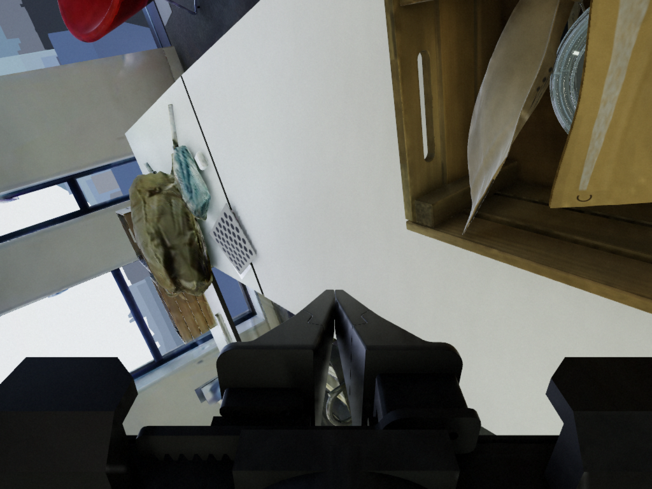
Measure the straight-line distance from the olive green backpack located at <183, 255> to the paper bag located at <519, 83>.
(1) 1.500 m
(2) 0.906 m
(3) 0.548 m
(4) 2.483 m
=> 1
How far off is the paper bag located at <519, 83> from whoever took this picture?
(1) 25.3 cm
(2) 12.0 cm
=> 1
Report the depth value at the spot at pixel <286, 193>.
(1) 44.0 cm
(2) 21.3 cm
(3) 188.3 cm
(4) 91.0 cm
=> 4
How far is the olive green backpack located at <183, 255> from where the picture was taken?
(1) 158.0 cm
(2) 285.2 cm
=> 1
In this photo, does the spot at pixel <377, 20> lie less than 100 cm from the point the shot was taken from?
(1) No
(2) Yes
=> 2
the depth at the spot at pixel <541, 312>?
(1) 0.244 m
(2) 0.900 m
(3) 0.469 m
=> 3
